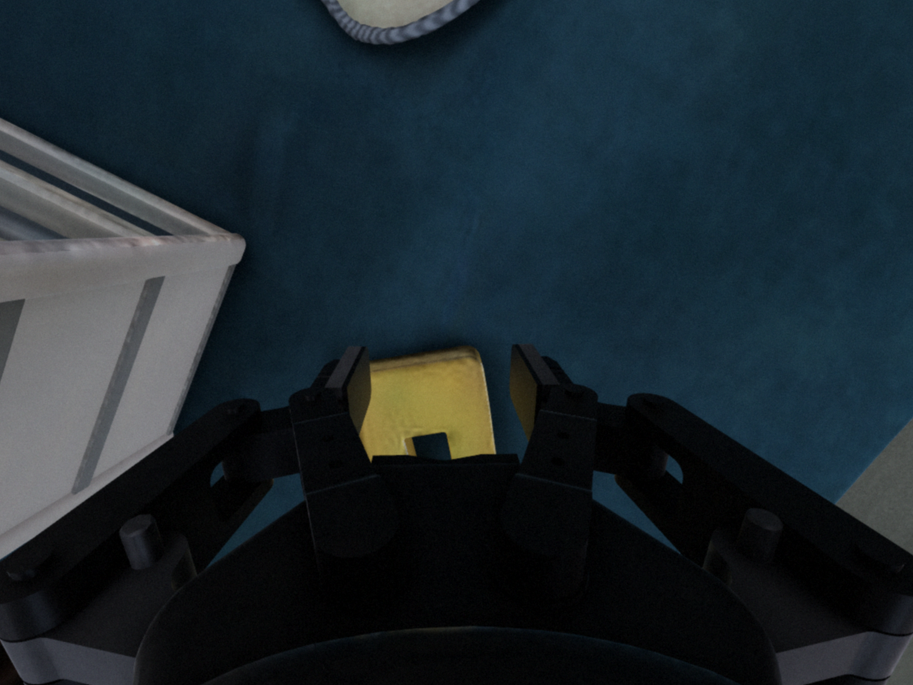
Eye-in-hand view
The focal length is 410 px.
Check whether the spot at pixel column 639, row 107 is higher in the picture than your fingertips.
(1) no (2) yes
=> (2)
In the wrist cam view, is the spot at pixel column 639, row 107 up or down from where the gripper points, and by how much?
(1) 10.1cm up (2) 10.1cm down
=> (1)
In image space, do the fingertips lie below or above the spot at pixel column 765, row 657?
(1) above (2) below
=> (1)
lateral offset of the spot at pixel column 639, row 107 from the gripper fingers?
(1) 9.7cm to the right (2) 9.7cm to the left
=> (1)
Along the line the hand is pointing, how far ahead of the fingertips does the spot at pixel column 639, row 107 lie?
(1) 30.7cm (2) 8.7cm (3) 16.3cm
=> (2)
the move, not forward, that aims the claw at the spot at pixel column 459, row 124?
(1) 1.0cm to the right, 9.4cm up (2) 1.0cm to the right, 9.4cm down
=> (1)
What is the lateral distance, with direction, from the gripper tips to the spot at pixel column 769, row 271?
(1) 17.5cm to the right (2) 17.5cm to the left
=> (1)
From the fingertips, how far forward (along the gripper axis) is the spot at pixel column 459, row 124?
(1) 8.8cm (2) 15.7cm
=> (1)
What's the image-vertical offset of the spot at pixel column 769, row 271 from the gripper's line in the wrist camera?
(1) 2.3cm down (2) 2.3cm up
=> (2)
